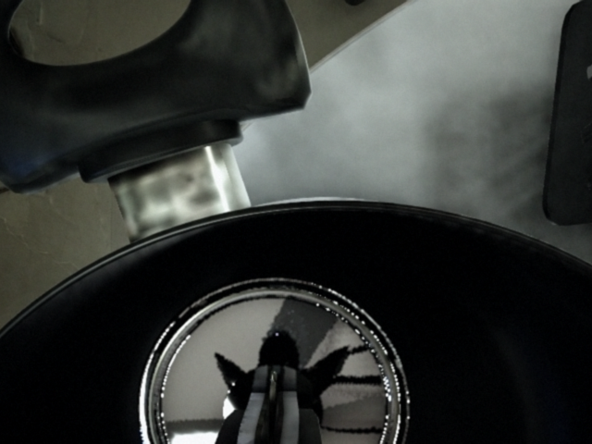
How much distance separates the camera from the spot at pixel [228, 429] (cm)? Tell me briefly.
From where the picture was taken, the spot at pixel [228, 429] is about 14.1 cm away.
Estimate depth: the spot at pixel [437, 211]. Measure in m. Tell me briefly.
Seen from the camera, the spot at pixel [437, 211] lies at a depth of 0.103 m.
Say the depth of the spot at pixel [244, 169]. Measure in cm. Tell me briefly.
The camera sees the spot at pixel [244, 169] at a depth of 21.1 cm.
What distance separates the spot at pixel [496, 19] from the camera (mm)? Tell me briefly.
Looking through the camera, the spot at pixel [496, 19] is about 201 mm away.
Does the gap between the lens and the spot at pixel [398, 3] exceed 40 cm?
Yes.
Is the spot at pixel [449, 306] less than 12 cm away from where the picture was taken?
No.
